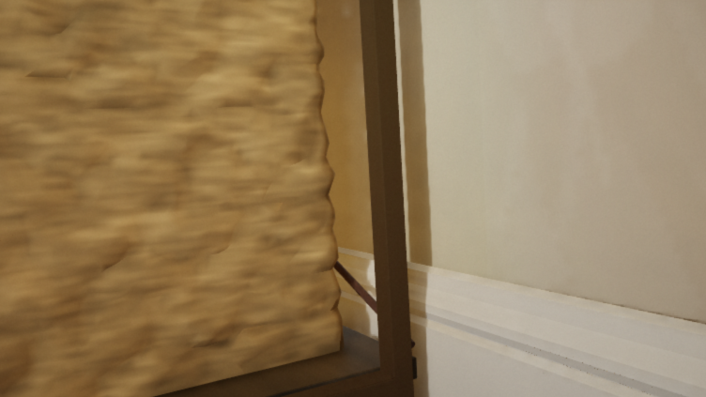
### Which is at less depth: point <652, 249> or point <468, 162>?
point <652, 249>

### From this vantage point, how far off is point <375, 85>?
37.5 centimetres

### Is point <300, 97> or is point <602, 223> the farther one from the camera?
point <300, 97>

